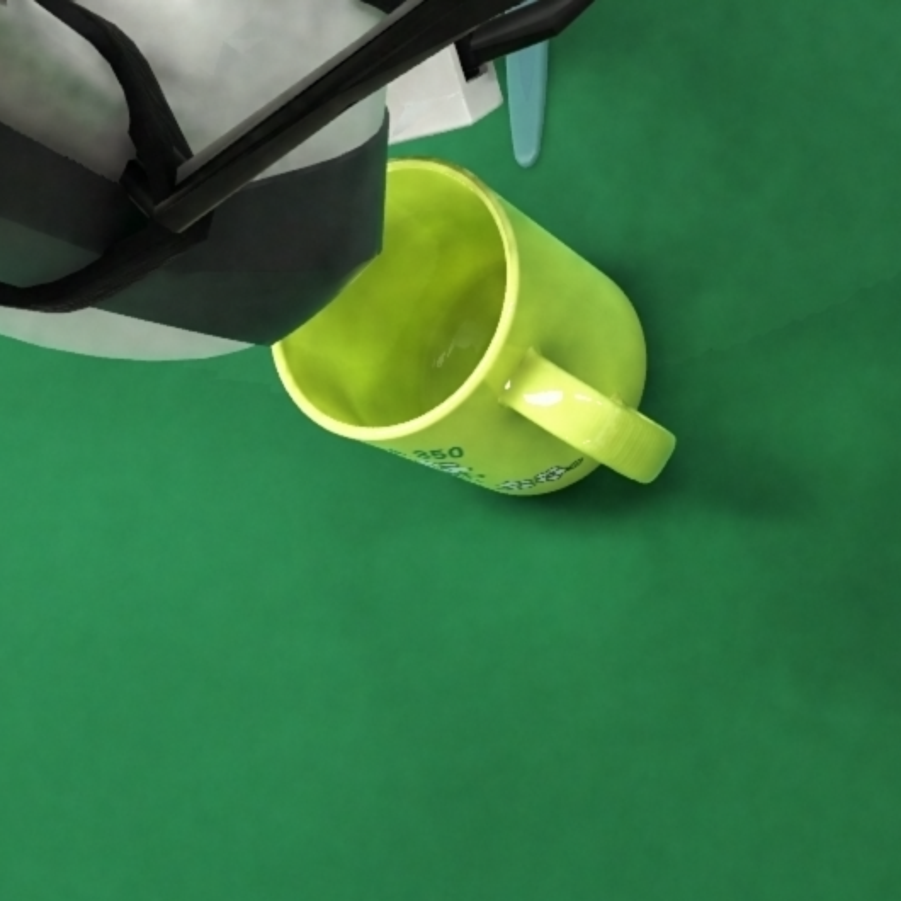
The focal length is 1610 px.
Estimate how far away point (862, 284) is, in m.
0.507
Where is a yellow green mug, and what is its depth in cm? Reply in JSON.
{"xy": [459, 362], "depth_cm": 56.2}
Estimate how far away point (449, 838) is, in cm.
54.1
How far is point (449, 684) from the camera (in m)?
0.550
